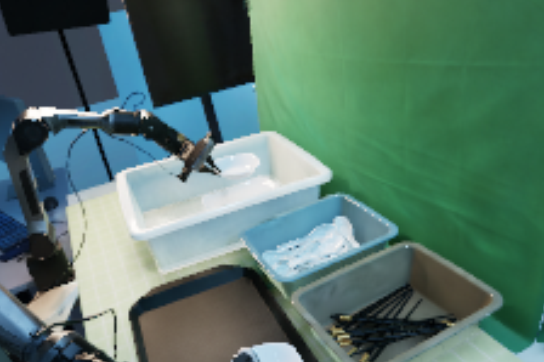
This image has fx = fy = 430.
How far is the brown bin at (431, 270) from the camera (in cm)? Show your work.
Actual size ≈ 22.0 cm
Opposite edges: (370, 255), (430, 359)
Apparent size = √((430 − 370)² + (359 − 255)²) = 120 px
Distance from the camera = focal length × actual size / apparent size = 430 × 22.0 / 120 = 78.8 cm
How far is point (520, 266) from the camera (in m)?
0.699
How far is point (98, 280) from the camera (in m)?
1.088
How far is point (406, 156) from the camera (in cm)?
86.1
